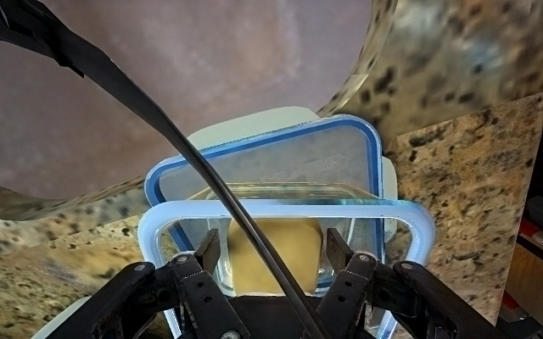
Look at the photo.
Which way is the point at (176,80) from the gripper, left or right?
Left.
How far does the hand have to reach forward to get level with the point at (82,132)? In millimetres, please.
~152 mm.
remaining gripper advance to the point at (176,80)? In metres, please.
~0.211 m.
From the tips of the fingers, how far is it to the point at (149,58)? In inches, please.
~13.9 in.
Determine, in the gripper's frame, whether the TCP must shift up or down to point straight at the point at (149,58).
Up.
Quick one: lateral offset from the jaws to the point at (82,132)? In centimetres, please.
28.2 cm to the left.
